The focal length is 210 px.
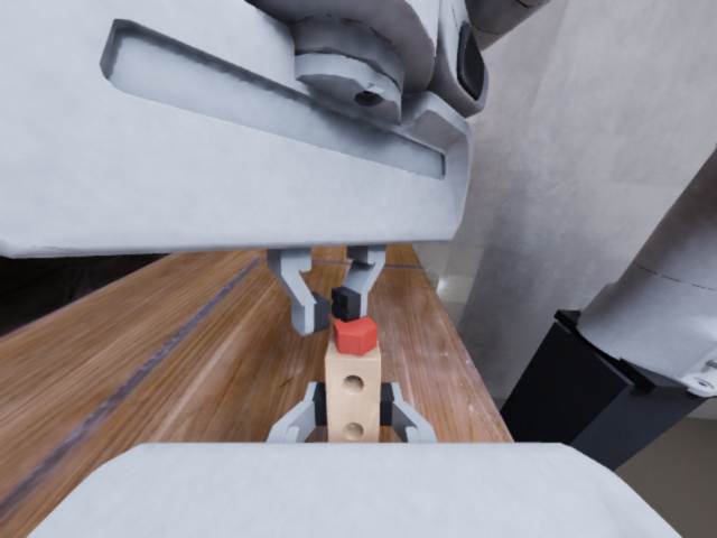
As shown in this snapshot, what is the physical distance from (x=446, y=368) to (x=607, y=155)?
2.901ft

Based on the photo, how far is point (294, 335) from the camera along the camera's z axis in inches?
14.48

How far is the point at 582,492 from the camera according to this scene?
7.4 cm

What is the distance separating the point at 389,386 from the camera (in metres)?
0.135

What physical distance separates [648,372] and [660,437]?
1.475m

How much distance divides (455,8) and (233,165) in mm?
108

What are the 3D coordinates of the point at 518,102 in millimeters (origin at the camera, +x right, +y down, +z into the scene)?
(466, -485, 622)

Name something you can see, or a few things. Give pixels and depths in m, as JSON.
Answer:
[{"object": "red hexagonal block", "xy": [361, 328], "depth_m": 0.115}, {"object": "wooden block", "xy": [351, 400], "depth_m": 0.116}]

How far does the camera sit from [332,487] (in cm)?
7.6

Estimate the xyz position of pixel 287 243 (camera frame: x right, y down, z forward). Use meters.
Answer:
(-0.028, -0.010, 0.083)

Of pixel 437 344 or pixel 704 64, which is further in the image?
pixel 704 64

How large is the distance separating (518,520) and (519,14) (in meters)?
0.227

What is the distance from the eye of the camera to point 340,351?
11.4cm

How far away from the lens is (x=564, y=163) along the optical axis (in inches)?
26.80

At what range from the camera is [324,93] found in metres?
0.079

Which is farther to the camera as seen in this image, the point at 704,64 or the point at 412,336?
the point at 704,64

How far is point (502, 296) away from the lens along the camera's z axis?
2.982 feet

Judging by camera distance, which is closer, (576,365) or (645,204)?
(576,365)
